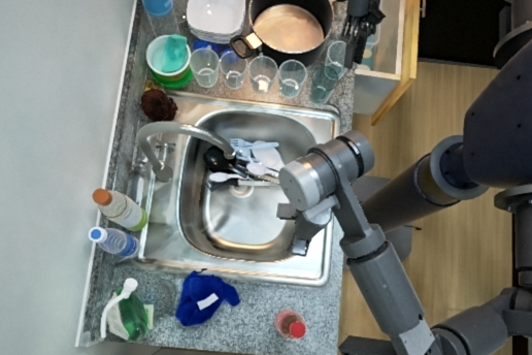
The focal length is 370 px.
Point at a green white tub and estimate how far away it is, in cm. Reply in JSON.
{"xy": [170, 76], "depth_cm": 102.9}
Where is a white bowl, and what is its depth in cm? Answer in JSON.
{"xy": [225, 19], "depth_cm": 106.9}
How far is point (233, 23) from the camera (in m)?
1.061
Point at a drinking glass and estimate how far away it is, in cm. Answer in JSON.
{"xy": [262, 73], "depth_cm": 107.7}
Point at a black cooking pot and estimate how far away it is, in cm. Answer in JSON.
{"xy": [291, 12], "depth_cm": 112.9}
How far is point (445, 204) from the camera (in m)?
1.144
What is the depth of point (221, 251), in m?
1.140
